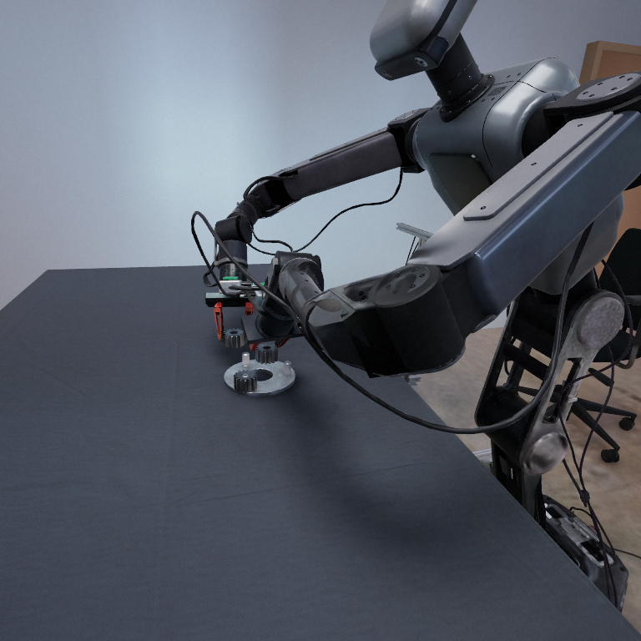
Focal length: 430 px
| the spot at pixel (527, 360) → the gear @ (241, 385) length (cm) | 60.7 |
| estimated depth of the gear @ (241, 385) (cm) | 76.7 |
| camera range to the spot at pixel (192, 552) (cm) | 47.1 |
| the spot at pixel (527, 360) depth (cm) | 92.1 |
